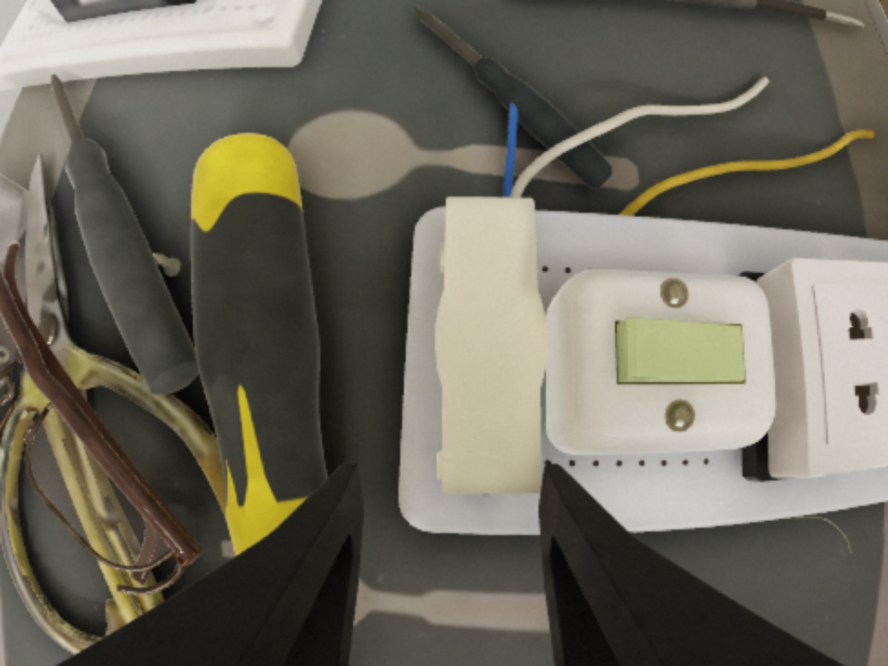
Say whether the arm needs to shift left or right to align with the surface at <801, 181>.
right

How far away is the dark grey screwdriver near <137, 268> from the hand's fingertips in centimeters? Leave out the unit.
12.3

How far must I push the gripper forward so the fingertips line up with the brown framed eyeglasses near <62, 443> in centimeters? Leave out the unit.
1.7

From the camera, how far is the yellow grey handled screwdriver near <270, 343> in centimeters? Leave out the unit.
13.5

Could you work out how far sideways the hand has to go to line up with the yellow grey handled screwdriver near <270, 343> in centimeters? Leave out the unit. Count right as positive.
-4.7

How far must the end effector travel sideways and vertically to aim directly at the surface at <197, 86> in centimeters? Leave out the unit. Use signs: + is right and up.
[-10.5, 7.8]

Which way to the brown framed eyeglasses near <62, 443> from the tool tip, left or right?
left

